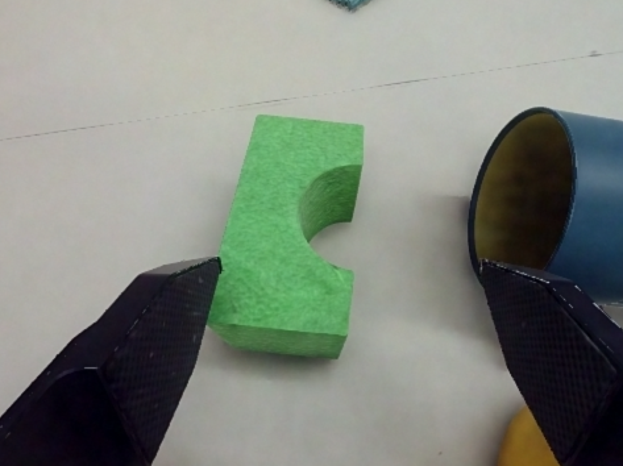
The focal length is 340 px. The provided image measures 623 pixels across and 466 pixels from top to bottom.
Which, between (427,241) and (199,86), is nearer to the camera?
(427,241)

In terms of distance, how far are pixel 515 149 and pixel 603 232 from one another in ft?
0.241

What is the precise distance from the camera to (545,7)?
0.302 metres

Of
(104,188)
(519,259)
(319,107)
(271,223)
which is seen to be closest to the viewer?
(271,223)

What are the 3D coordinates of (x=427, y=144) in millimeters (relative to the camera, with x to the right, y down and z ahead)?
(77, -58, 219)

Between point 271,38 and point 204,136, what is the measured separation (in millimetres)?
109

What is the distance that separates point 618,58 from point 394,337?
1.008 ft

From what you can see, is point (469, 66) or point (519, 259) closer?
point (519, 259)

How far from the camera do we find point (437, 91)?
244 mm

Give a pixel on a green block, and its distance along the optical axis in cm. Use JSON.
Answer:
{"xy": [307, 165], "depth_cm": 14.8}

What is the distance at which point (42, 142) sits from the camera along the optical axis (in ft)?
0.726

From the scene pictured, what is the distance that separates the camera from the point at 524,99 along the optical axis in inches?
9.45

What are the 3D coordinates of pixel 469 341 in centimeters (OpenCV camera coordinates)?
(7.6, 5.2, 15.5)

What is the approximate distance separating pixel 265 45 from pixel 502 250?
0.225m

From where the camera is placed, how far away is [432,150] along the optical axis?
216mm

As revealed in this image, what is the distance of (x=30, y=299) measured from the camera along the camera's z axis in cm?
17.1

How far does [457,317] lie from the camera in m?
0.161

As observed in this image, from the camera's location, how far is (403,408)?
5.58 inches
